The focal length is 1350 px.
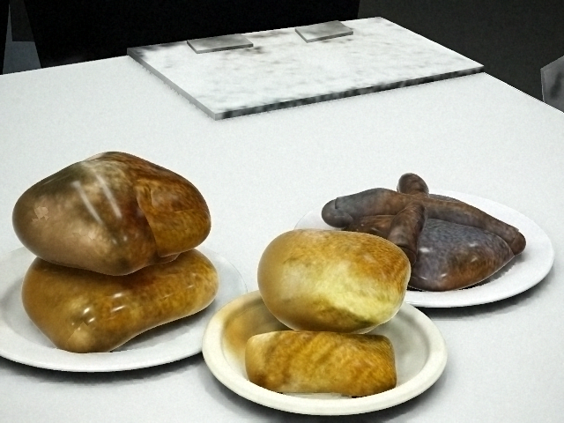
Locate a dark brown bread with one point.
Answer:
(447, 242)

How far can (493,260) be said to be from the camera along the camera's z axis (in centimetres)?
92.7

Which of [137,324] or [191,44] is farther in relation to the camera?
[191,44]

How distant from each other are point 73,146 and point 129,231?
13.28 inches

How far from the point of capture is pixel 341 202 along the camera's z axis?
3.147 feet

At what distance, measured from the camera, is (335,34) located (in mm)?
1409

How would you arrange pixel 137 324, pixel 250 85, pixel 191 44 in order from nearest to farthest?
pixel 137 324 → pixel 250 85 → pixel 191 44

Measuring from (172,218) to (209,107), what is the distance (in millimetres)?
381

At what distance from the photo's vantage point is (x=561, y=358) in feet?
2.780

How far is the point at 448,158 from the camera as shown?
114.0 centimetres

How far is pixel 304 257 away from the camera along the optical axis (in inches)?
32.27

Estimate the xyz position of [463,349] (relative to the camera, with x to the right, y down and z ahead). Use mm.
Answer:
(114, 87, 855)

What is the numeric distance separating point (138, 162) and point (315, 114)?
37.3cm

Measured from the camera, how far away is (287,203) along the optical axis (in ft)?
3.452

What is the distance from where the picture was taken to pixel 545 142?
1.176m

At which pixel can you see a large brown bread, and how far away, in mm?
(141, 203), 847 mm

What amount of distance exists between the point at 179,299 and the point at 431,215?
0.661ft

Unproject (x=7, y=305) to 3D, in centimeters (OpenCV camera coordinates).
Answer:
(-18.0, 6.2, 88.9)

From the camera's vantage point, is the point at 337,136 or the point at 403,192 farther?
the point at 337,136

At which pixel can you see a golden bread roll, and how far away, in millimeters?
[331,288], 801 millimeters
